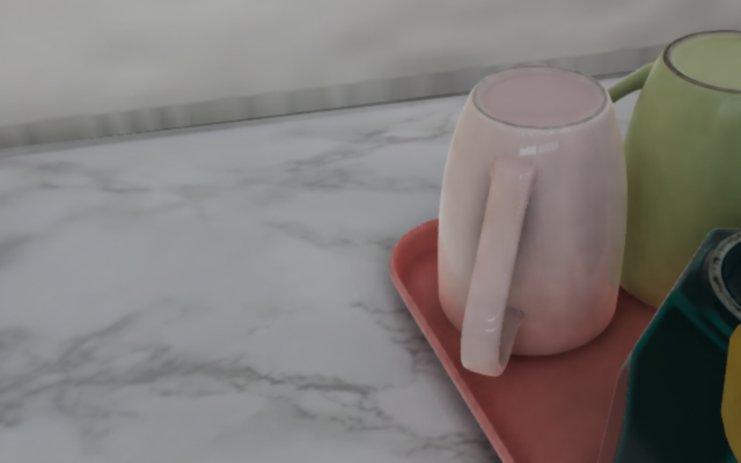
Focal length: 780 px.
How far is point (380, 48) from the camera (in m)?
0.532
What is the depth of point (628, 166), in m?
0.332
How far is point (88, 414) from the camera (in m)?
0.327
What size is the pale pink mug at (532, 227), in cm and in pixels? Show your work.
True size ≈ 12.0 cm
Edges: (532, 64), (532, 355)
Size in pixels = 355 - 64 = 291 px
